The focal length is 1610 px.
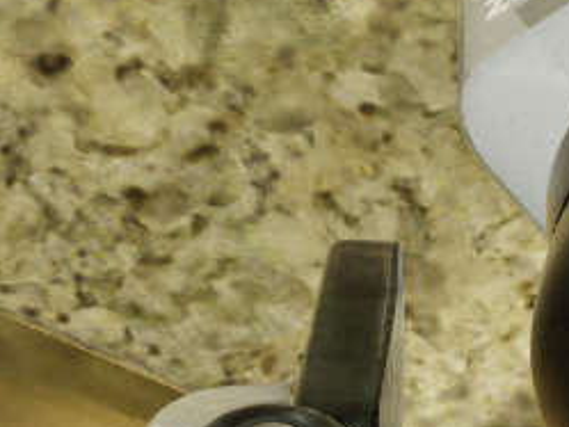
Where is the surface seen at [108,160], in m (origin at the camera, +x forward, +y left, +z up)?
(0.344, 0.037, 0.011)

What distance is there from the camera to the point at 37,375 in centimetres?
48.6

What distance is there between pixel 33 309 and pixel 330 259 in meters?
0.23

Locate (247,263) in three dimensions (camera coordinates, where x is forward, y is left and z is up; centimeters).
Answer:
(35.5, 0.8, -1.1)

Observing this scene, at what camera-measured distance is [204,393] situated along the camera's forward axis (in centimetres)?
13.4

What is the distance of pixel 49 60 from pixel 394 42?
0.07m

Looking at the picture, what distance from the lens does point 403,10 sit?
12.52 inches

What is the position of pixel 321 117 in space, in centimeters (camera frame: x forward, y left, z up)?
(33.3, -0.8, 2.0)

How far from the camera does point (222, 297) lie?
0.36 m

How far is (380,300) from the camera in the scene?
0.469ft

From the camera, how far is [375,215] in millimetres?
345

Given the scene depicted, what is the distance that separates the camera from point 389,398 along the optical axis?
0.14 meters

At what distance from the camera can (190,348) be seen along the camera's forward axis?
37.0 centimetres

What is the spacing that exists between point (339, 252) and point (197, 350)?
0.22m

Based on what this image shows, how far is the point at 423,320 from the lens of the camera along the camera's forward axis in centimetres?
36.0
